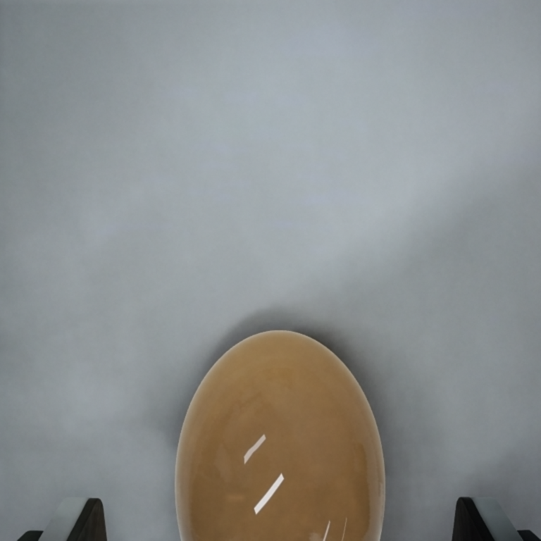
By how much does the camera's distance to the spot at (141,477) exceed its distance to the spot at (478,86)?
A: 29 millimetres
B: 75 millimetres
C: 47 millimetres
A
Please tell me the depth of the spot at (356,308) as seen from the camera.
A: 132 millimetres
B: 426 millimetres
C: 238 millimetres
A
What's the distance from my viewpoint to the spot at (190,382)?
A: 83 millimetres
B: 138 millimetres
B
Please report the distance between the lens and the spot at (232,67).
A: 53 millimetres
B: 116 millimetres
B
Find the distance between the spot at (225,530) and the camera.
A: 101 millimetres
B: 56 millimetres
A
What's the depth of the spot at (227,413) in this frame?
A: 103 millimetres
B: 202 millimetres
A
How far off is the spot at (227,413) from the spot at (232,67)?
A: 70 millimetres
B: 36 millimetres
A
